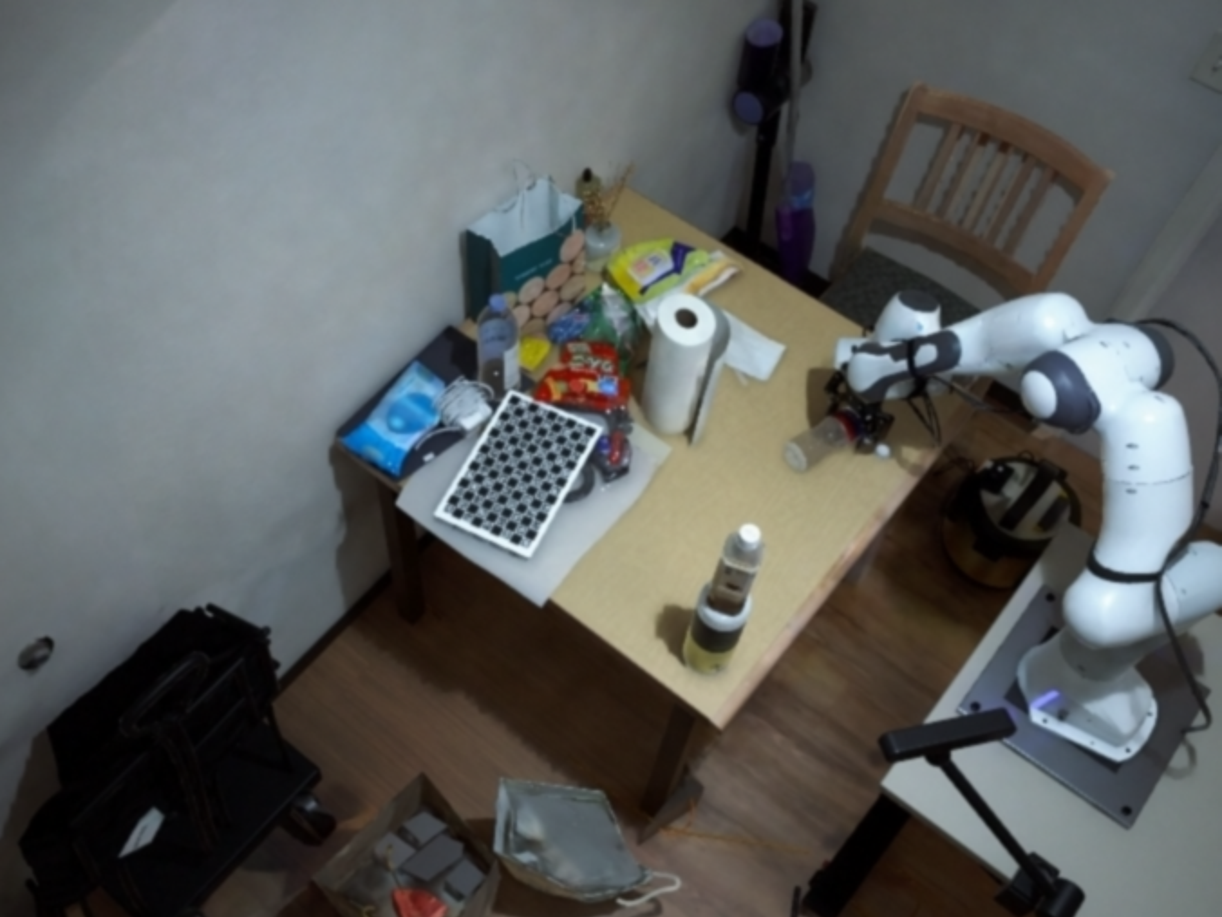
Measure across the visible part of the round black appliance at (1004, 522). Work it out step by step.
True size ≈ 33.7 cm
Endpoints: (938, 528), (1080, 517)
Apparent size = √((1080 - 938)² + (528 - 517)²) = 142 px
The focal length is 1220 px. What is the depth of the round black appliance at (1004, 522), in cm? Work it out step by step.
Depth = focal length · true size / apparent size = 1220 · 33.7 / 142 = 289.5 cm
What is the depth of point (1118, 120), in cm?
255.9
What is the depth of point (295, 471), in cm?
232.5
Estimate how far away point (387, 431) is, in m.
2.31
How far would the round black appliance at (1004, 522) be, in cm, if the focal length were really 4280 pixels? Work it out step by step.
Depth = focal length · true size / apparent size = 4280 · 33.7 / 142 = 1015.7 cm
